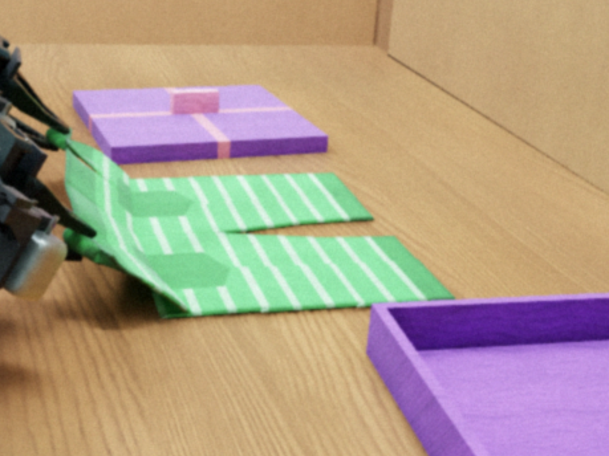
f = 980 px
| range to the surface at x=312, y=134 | 1.101 metres. |
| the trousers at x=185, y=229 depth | 0.858 metres. |
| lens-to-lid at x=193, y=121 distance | 1.116 metres. |
